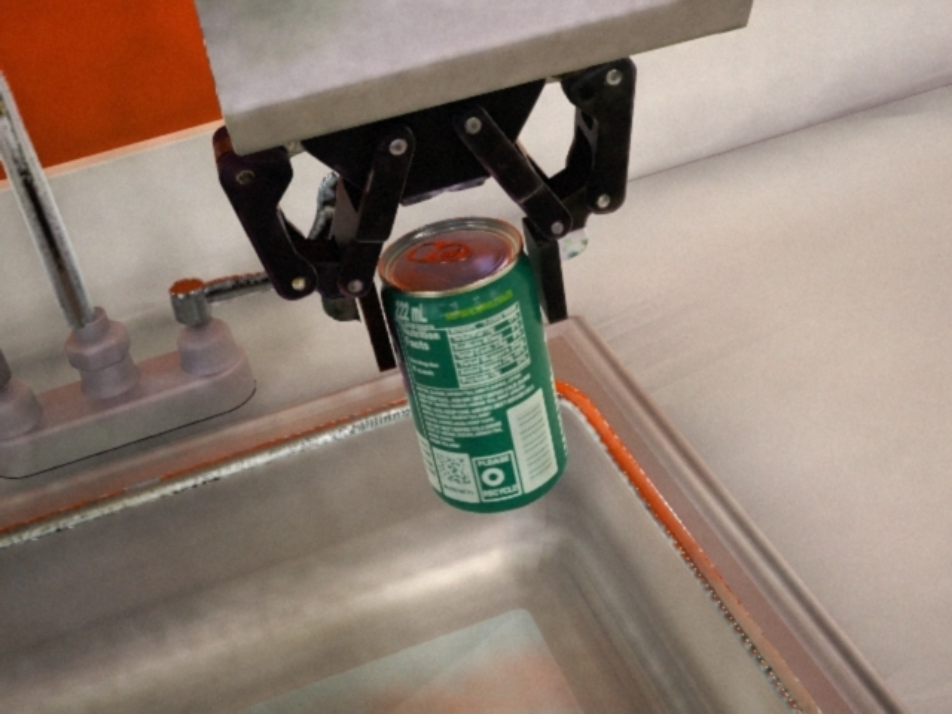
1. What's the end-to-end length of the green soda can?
113 mm.
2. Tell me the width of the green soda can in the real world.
I'd say 55 mm.
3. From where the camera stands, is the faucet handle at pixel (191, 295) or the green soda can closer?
That's the green soda can.
